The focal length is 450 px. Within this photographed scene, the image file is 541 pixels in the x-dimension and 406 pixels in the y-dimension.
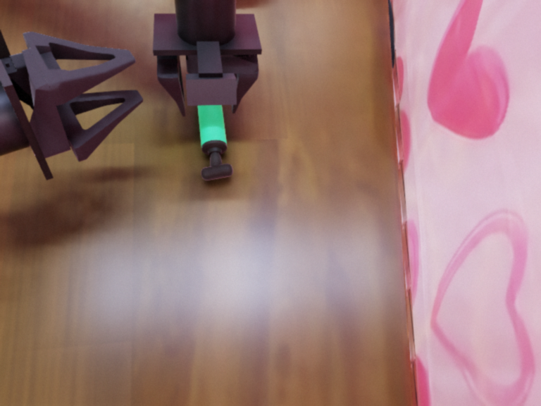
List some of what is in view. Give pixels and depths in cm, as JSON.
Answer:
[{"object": "green hand pump", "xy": [208, 144], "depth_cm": 50.6}]

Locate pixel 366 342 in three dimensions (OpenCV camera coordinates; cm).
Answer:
(10.1, 14.6, 47.0)

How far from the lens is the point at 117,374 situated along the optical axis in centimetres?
43.0

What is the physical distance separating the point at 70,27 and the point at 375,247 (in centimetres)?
47.4

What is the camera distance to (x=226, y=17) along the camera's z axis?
0.412 metres

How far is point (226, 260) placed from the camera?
486 millimetres

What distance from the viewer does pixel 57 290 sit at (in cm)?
45.3

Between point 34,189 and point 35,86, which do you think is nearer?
point 35,86

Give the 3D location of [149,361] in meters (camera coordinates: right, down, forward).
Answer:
(-0.118, 0.155, 0.438)

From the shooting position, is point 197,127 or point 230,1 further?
point 197,127

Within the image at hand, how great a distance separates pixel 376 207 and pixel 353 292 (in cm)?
10.7

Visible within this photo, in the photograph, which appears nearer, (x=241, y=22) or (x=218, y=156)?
(x=241, y=22)

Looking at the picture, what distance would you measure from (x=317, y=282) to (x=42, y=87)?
32.0cm

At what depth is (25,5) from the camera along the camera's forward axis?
0.585 meters

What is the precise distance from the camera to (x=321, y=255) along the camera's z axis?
50.1 centimetres

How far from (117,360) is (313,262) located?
8.74 inches

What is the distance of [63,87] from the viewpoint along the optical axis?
32.6 centimetres

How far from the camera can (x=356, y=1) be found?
659 mm
